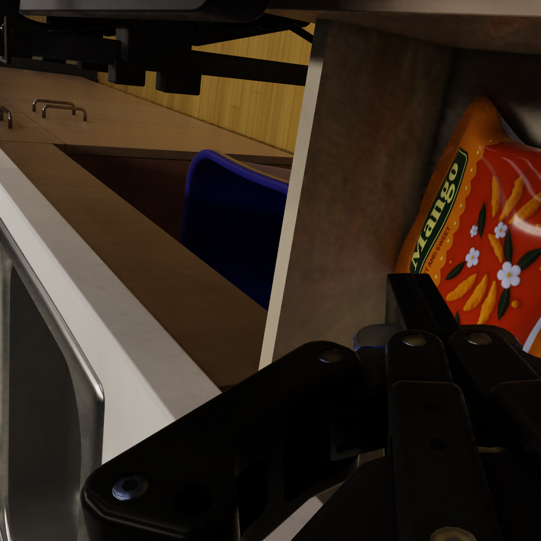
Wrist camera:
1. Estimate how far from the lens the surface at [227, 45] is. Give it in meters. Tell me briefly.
About 1.944 m from the camera.
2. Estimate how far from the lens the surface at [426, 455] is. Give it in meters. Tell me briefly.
About 0.083 m from the camera.
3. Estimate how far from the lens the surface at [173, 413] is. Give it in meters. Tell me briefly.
About 0.314 m from the camera.
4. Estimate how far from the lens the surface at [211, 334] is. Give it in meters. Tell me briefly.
About 0.481 m from the camera.
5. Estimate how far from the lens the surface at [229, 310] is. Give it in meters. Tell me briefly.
About 0.532 m from the camera.
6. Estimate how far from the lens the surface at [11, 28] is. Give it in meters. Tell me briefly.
About 0.355 m from the camera.
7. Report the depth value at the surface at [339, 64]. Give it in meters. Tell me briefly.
Roughly 0.306 m from the viewpoint.
